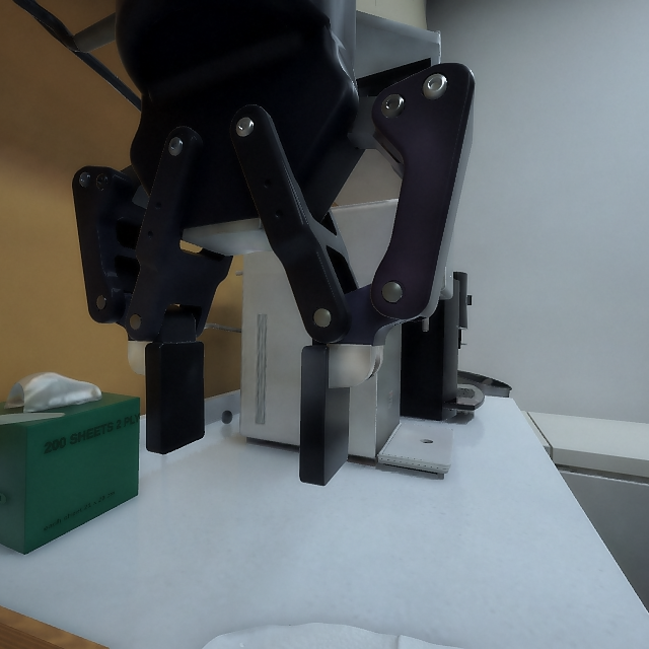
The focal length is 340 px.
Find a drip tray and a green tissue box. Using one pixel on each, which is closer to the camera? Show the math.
Drip tray: at (434, 459), depth ≈ 47.5 cm
Green tissue box: at (13, 504), depth ≈ 30.5 cm
Depths: 30.5 < 47.5
Closer to the camera: green tissue box
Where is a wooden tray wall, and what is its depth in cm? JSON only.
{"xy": [26, 635], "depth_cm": 19.7}
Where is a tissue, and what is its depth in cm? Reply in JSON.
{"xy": [49, 393], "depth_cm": 34.0}
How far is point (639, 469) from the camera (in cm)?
91.0
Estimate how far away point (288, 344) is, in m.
0.55
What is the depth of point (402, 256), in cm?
8.0
